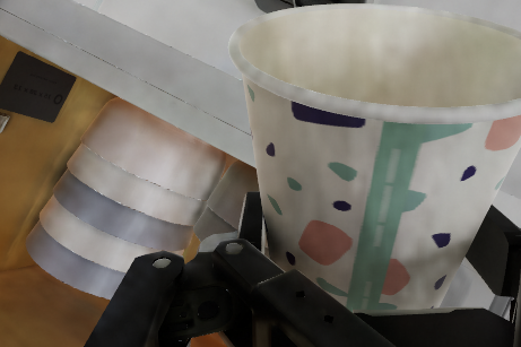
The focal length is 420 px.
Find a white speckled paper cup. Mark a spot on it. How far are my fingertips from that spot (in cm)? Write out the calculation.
Where the fingertips would meet: at (351, 204), depth ≈ 16.9 cm
White speckled paper cup: at (370, 175), depth ≈ 9.2 cm
Forward = object depth − fingertip depth = 9.2 − 16.9 = -7.7 cm
Right of the fingertips ≈ -0.8 cm
Down from the fingertips ≈ -1.9 cm
Distance = √(forward² + right² + down²) = √((-7.7)² + (-0.8)² + (-1.9)²) = 8.0 cm
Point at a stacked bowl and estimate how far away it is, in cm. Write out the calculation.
Pixel: (94, 173)
Edges: (126, 206), (140, 177)
Size in pixels = √((140 − 126)² + (206 − 177)²) = 32 px
Actual size ≈ 3.3 cm
Depth = focal length × actual size / size in pixels = 420 × 3.3 / 32 = 43.3 cm
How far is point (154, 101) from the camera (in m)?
0.301
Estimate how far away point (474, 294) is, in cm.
28.9
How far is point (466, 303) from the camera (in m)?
0.296
